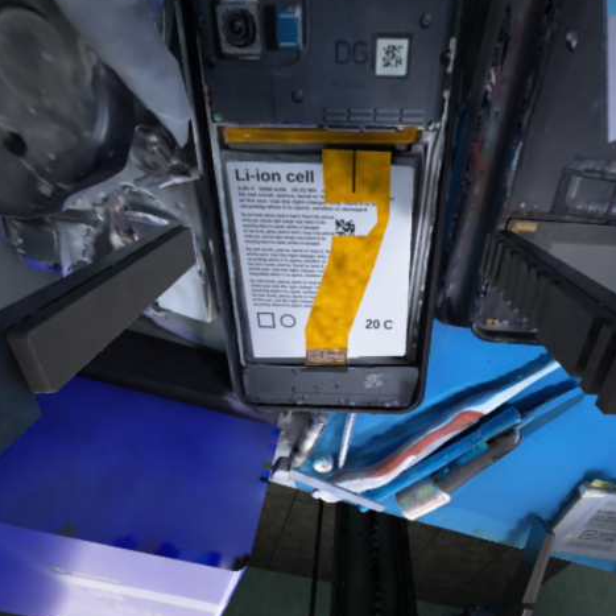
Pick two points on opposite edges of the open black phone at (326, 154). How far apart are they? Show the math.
True span ~ 7.4 cm
Opposite edges: (212, 154), (443, 154)
Span in the image = 443 - 212 = 231 px
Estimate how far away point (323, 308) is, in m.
0.130
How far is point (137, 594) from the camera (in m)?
0.122
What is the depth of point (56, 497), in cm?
11.2
